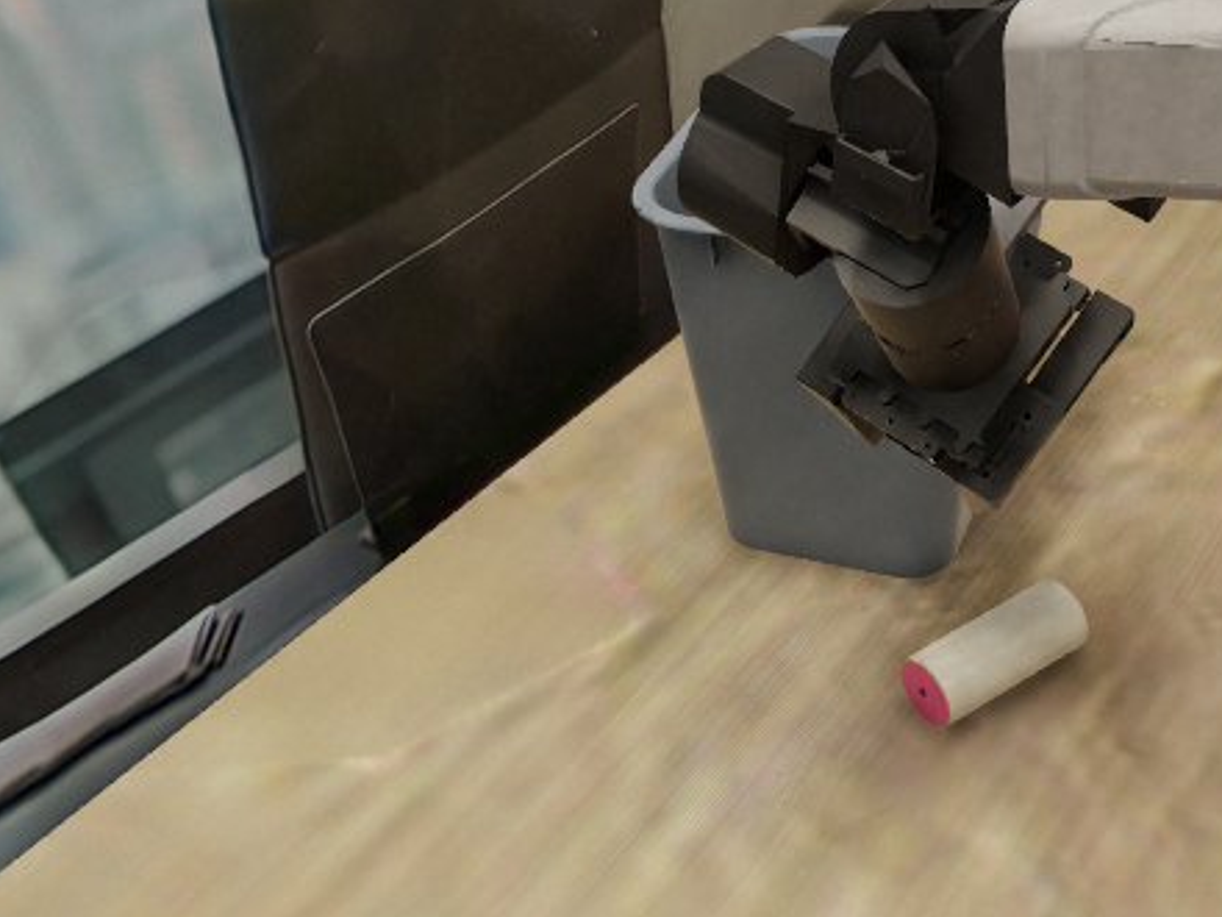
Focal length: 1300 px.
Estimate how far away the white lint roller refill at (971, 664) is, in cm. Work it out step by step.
Physical size: about 10.7 cm
Endpoints: (911, 701), (1077, 602)
Size in pixels = sqrt((1077 - 911)^2 + (701 - 602)^2) = 193 px
Distance = focal length * physical size / size in pixels = 1300 * 10.7 / 193 = 72.1 cm
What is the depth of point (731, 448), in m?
0.78
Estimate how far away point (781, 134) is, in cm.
46.1
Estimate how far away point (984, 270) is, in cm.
45.6
